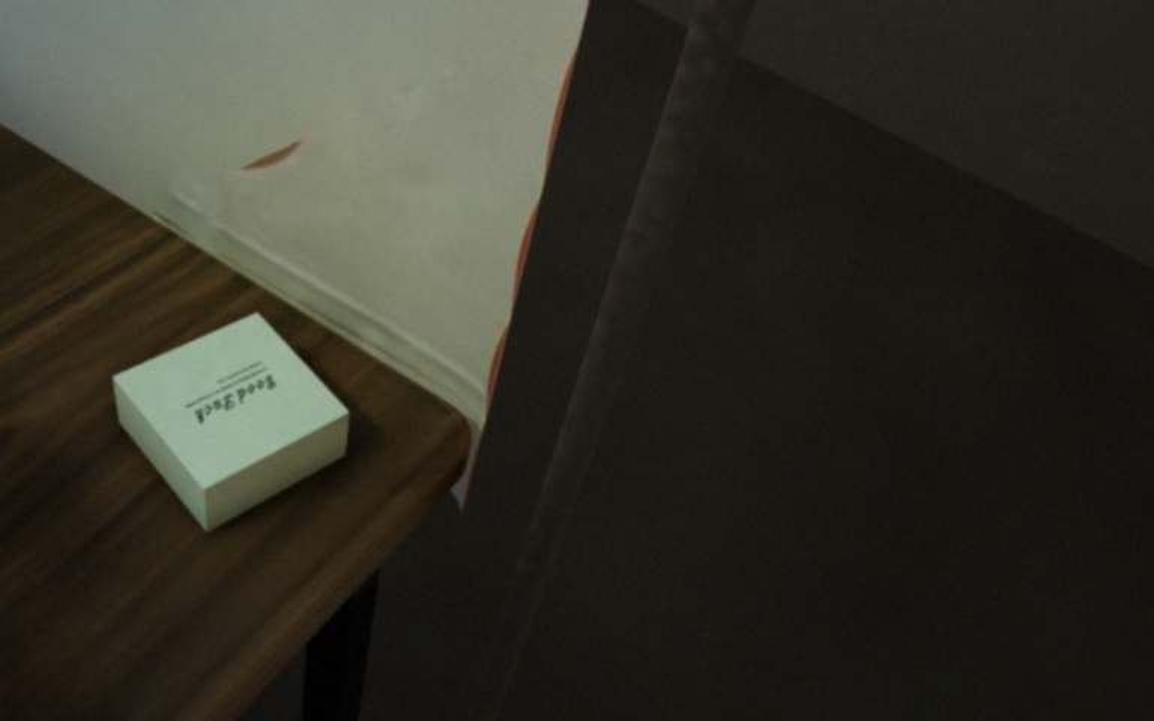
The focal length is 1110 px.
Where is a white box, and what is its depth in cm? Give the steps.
Position in the image: (202, 430)
Opposite edges: (150, 460), (310, 370)
Span in the image = sqrt((310 - 150)**2 + (460 - 370)**2) = 184 px
True span ~ 8.4 cm
Distance = focal length * true span / span in the image = 1110 * 8.4 / 184 = 50.7 cm
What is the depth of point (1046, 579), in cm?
156.1
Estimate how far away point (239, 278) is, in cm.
61.9
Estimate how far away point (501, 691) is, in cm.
84.8
